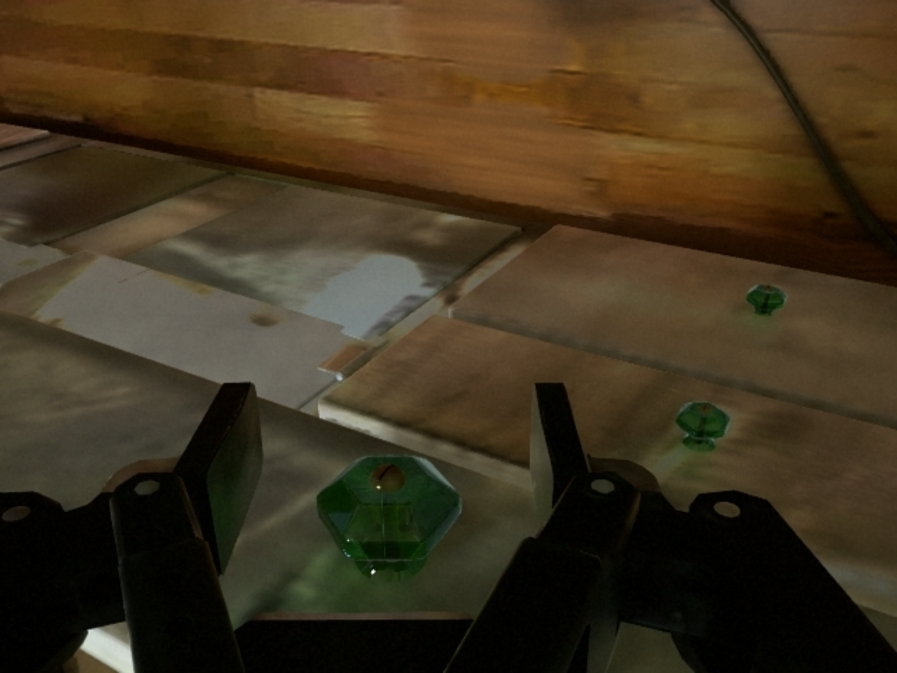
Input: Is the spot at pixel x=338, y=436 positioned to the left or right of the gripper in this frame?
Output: left
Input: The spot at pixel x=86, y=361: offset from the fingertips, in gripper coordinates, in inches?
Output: 4.3 inches to the left, 1.1 inches down, 3.4 inches forward
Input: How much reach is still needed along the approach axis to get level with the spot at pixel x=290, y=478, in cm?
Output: about 2.3 centimetres
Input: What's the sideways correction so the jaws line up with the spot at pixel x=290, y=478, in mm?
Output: 30 millimetres to the left
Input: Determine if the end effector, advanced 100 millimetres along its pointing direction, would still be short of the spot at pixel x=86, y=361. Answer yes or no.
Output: no
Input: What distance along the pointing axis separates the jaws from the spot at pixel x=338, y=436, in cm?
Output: about 4.2 centimetres
